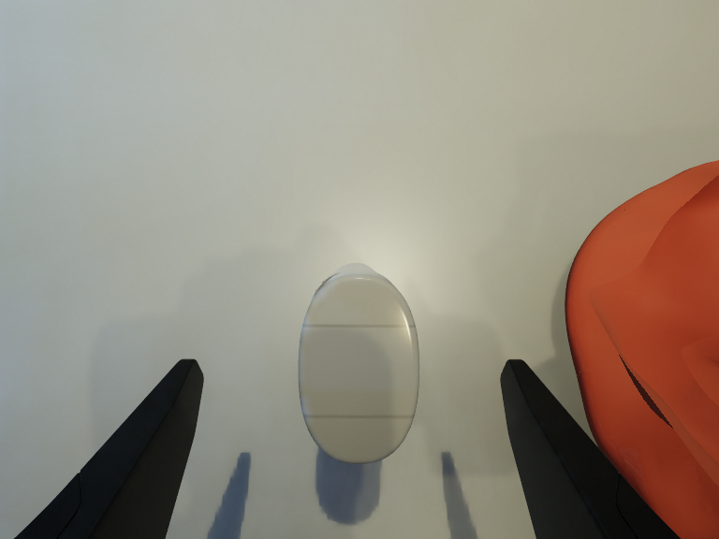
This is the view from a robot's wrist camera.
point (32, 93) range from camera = 26.5 cm.
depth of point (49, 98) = 26.3 cm.
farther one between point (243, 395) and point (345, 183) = Point (345, 183).
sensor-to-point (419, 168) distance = 24.7 cm.
